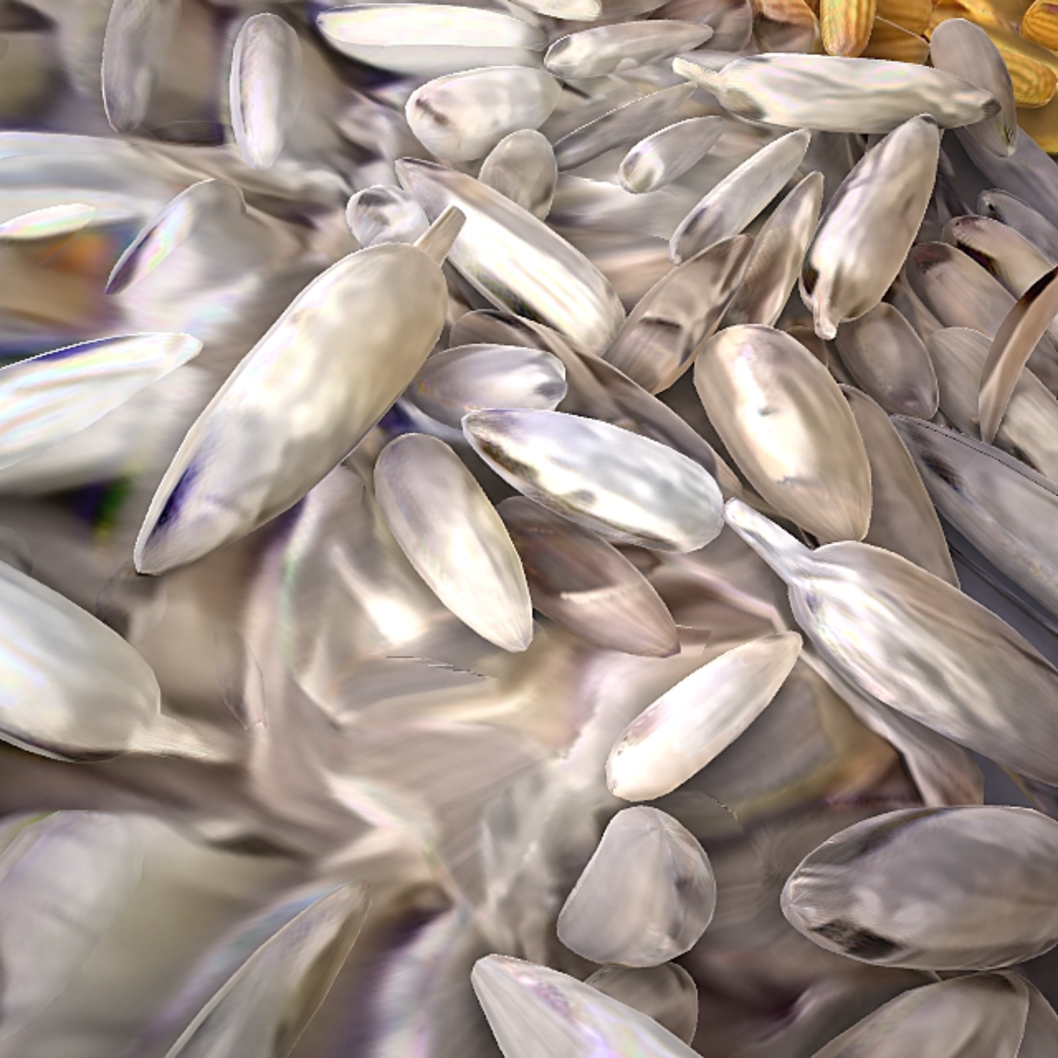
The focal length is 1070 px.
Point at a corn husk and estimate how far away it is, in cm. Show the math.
Location: (705, 286)
Opposite edges: (656, 282), (717, 325)
Size in the image = sqrt((717 - 656)^2 + (325 - 282)^2) = 75 px
Physical size ≈ 4.8 cm
Distance from the camera = focal length * physical size / size in the image = 1070 * 4.8 / 75 = 68.5 cm
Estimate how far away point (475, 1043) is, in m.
0.47
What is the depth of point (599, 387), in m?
0.65
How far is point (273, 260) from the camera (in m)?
0.64
